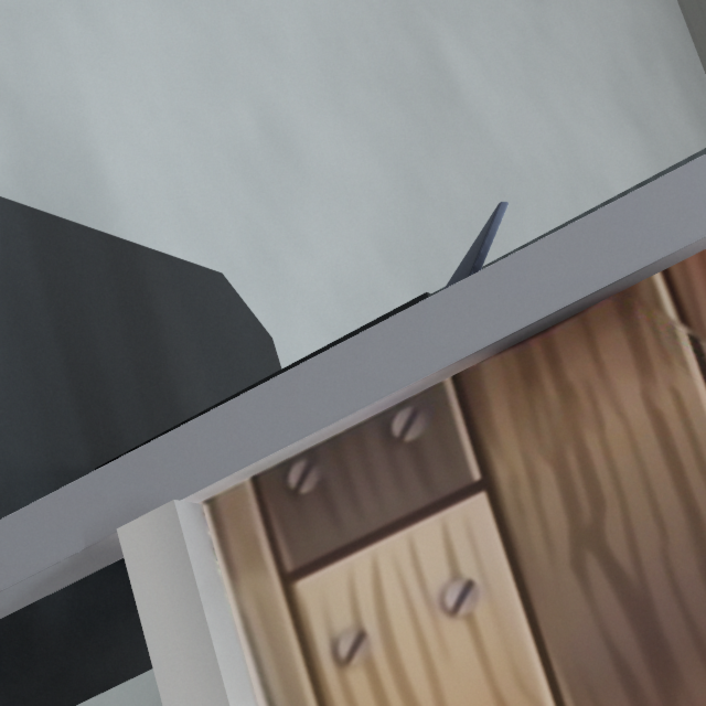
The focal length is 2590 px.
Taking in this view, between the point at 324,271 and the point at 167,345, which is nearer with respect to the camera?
the point at 167,345

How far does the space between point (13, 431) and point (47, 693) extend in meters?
0.24

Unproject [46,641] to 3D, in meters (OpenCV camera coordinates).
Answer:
(-0.243, 0.229, 2.049)

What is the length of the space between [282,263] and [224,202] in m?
0.12

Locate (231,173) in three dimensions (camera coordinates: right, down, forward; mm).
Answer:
(-154, -227, 3271)

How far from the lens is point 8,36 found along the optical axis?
9.682 feet

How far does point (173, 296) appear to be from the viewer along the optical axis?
2.47 m

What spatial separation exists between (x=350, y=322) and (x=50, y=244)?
42.67 inches

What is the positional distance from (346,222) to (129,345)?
3.832ft

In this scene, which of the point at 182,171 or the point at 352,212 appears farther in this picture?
the point at 352,212

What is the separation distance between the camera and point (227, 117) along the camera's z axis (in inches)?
131.26

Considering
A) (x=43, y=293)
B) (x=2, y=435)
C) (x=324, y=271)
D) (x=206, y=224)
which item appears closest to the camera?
(x=2, y=435)

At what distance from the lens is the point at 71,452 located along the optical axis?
2199 millimetres

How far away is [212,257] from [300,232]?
260mm

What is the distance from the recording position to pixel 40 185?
2865 millimetres

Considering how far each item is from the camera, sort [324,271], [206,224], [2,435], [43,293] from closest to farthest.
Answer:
[2,435], [43,293], [206,224], [324,271]

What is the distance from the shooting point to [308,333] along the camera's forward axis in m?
3.25

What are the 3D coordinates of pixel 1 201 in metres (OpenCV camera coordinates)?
(-0.310, -0.134, 2.285)

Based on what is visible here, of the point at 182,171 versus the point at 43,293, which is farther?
the point at 182,171

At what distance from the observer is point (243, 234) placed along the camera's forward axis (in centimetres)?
322.5

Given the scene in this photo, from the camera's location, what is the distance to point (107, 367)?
2310 mm

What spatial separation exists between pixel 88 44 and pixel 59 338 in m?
0.92

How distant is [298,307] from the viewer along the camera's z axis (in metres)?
3.26
